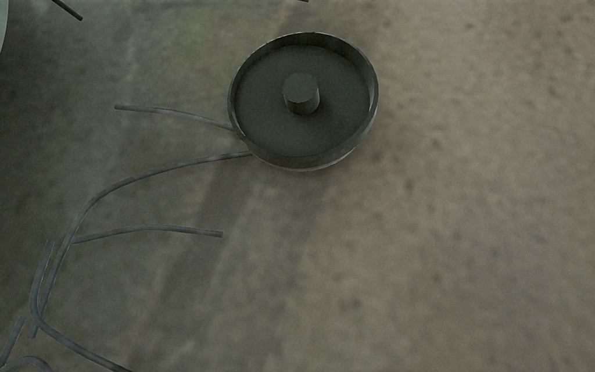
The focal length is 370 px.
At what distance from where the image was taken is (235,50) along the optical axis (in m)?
0.471

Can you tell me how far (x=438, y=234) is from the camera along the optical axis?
1.307 feet

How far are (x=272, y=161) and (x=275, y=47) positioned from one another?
13.9 cm

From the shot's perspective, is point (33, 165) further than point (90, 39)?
No

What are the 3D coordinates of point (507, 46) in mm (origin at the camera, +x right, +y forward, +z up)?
(266, 473, 176)

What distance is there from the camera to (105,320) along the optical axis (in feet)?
1.220

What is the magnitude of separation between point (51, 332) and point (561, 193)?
0.544m

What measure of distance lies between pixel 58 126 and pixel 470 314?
0.499 m

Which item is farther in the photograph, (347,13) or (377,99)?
(347,13)

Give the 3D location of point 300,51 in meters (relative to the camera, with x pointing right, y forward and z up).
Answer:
(0.003, 0.421, 0.152)

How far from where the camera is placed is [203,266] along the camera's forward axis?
388 millimetres

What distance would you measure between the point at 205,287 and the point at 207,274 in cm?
1.3

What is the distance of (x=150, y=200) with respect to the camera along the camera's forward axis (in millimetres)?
410

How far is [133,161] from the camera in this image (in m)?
0.425

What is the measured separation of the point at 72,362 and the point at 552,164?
0.545 m

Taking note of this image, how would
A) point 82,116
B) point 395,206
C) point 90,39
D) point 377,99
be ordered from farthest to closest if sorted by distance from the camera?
point 90,39
point 82,116
point 395,206
point 377,99

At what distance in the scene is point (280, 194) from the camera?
412 mm

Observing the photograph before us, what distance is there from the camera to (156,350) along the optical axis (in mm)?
363

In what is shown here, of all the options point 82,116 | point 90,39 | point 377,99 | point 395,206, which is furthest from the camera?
point 90,39

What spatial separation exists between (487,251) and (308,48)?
294 mm

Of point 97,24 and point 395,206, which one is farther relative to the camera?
point 97,24

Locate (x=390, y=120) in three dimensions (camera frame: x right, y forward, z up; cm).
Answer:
(11.0, 44.1, 7.7)

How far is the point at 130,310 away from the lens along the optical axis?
37.5cm
